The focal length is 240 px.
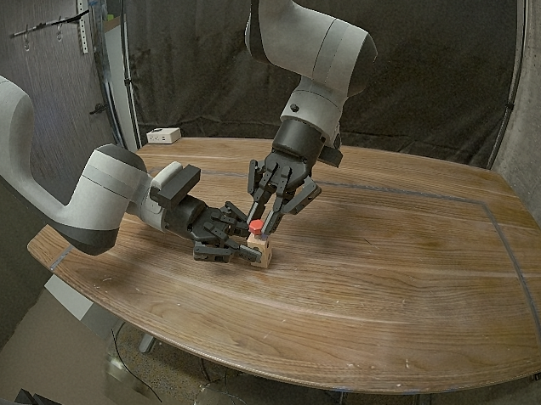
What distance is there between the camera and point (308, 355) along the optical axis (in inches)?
11.03

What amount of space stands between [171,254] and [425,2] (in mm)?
987

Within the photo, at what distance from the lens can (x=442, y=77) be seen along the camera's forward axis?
58.1 centimetres

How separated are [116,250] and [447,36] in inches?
43.48

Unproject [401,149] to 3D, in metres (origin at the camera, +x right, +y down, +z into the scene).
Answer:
(0.472, -0.191, 0.775)

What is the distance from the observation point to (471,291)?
12.34 inches

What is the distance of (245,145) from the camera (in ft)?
2.747

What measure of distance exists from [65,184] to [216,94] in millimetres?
1618

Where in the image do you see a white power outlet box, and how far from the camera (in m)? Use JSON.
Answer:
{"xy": [167, 138], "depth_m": 0.897}

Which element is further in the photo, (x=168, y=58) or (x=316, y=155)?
(x=168, y=58)

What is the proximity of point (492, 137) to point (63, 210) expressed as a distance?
1.243 m

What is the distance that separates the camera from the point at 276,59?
0.280 metres

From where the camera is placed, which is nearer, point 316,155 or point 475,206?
point 316,155

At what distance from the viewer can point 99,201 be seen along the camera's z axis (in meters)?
0.291

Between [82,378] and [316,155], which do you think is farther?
[82,378]

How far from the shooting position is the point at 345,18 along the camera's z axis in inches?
22.46

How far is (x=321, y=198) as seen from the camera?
56.5cm

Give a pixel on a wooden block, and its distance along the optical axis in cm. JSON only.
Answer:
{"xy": [264, 241], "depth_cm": 37.6}

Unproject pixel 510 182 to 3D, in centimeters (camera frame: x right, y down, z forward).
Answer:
(90.2, -7.6, 58.7)
